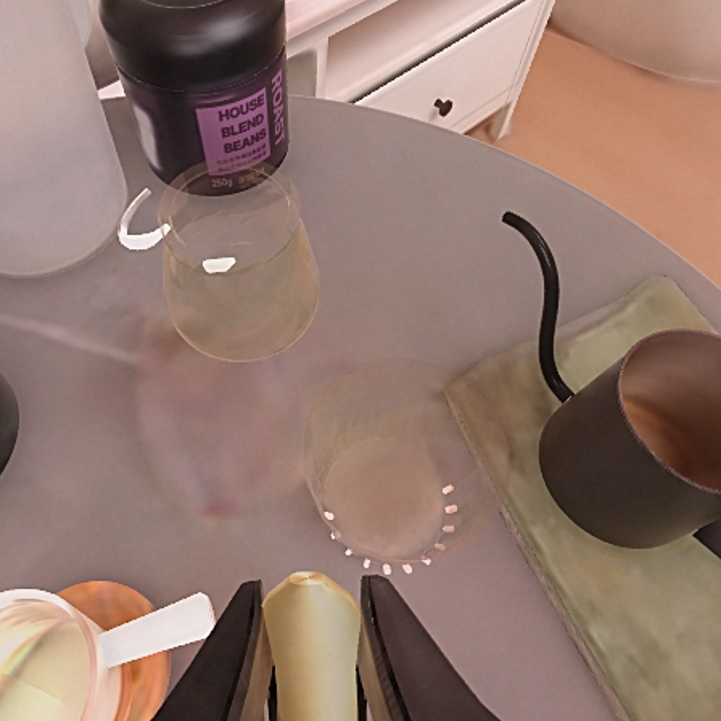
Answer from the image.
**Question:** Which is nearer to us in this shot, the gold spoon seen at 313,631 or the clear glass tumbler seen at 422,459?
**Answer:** the gold spoon

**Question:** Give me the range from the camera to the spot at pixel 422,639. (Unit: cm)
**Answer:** 7.7 centimetres

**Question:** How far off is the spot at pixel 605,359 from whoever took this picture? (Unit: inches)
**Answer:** 13.9 inches

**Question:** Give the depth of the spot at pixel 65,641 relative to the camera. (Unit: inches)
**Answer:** 10.2 inches

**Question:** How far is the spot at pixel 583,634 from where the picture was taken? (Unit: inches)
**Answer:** 11.4 inches

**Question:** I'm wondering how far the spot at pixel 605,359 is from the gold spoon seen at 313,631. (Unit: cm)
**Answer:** 30.7 centimetres

